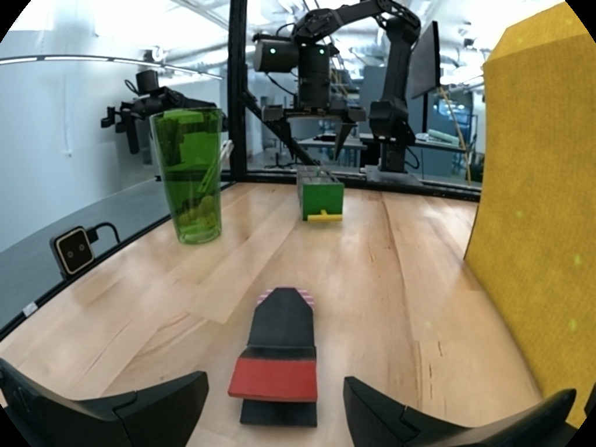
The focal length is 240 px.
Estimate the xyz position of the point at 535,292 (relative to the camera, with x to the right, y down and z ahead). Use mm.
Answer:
(173, 50, 108)

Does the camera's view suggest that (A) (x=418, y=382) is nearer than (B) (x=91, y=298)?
Yes

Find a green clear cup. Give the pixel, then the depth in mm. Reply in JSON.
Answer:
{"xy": [179, 144], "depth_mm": 215}

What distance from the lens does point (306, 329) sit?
0.132m

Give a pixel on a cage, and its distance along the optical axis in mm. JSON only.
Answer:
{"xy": [314, 198], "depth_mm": 329}

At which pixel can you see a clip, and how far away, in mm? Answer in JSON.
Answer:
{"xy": [290, 361], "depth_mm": 95}

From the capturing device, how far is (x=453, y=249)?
0.846ft

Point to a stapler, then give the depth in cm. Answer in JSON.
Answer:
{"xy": [455, 145], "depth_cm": 80.7}

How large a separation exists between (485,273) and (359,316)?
140 mm

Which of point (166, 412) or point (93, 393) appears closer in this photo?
point (166, 412)

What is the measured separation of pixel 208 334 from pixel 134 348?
0.060 m

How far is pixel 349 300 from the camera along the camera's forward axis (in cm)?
18.9

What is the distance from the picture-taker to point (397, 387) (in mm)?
111

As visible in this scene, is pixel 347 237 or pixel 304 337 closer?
pixel 304 337

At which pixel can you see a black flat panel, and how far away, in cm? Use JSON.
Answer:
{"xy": [420, 85], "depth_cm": 107.7}

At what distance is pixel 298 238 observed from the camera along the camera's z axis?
29.3 centimetres

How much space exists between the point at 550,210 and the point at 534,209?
0.018m

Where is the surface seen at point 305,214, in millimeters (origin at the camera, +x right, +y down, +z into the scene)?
(10, -13, 338)

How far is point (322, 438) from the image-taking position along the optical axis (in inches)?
3.39

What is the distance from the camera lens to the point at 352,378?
76mm

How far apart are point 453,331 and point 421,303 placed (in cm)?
3.9

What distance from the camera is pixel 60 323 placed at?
127 millimetres
